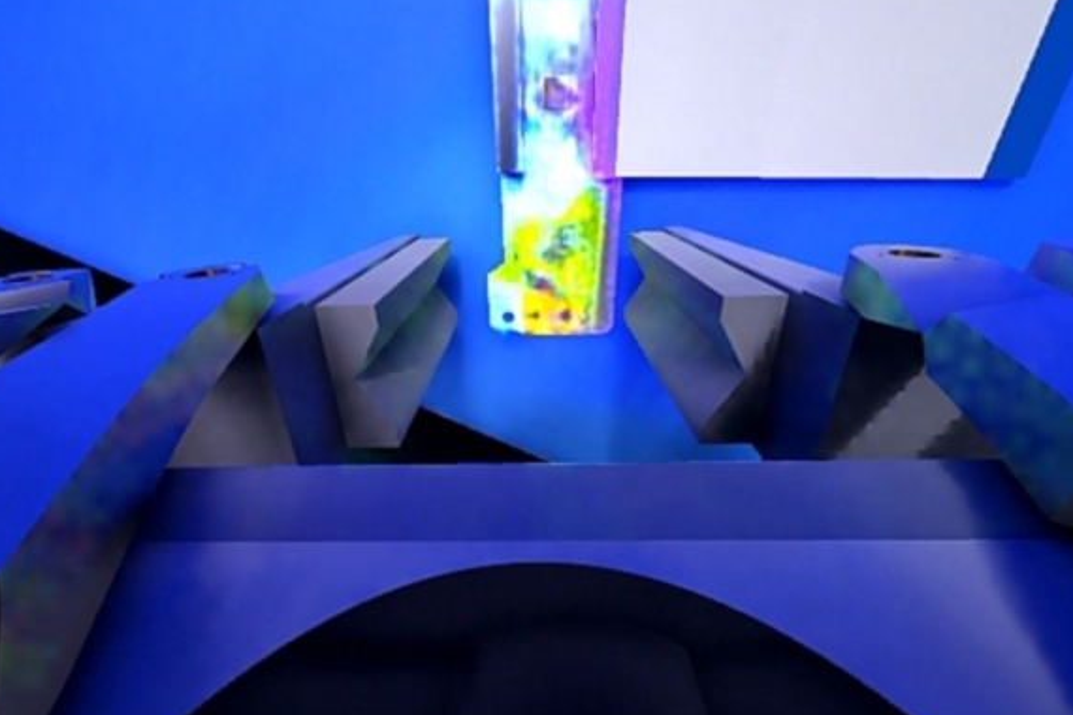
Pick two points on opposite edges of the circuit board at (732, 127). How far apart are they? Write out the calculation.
Actual size ≈ 12.1 cm
Endpoints: (495, 127), (1048, 127)
Size in pixels = 1048 - 495 = 553 px
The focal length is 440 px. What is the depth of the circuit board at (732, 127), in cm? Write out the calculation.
Depth = focal length × actual size / size in pixels = 440 × 12.1 / 553 = 9.6 cm
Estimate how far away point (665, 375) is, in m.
0.076
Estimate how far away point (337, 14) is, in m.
0.093
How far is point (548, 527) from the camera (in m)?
0.018
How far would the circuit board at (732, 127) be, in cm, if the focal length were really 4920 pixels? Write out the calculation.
Depth = focal length × actual size / size in pixels = 4920 × 12.1 / 553 = 107.7 cm
